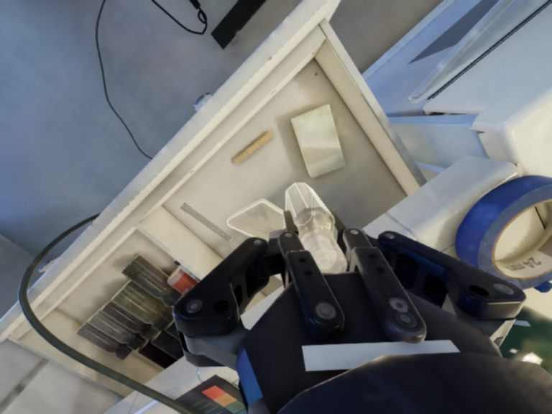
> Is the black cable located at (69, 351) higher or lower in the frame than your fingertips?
In the frame, the black cable located at (69, 351) appears lower than the fingertips.
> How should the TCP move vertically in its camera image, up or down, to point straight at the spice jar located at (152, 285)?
Camera frame says down.
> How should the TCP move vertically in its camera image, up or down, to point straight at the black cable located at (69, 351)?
Camera frame says down.
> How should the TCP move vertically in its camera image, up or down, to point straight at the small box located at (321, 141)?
Camera frame says up.
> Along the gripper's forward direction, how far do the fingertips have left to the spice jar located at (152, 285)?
Around 17.0 cm forward.
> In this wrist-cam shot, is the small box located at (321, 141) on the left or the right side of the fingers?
That's right.
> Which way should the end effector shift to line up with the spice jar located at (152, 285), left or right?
I'm going with left.
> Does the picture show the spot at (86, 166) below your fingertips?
No.
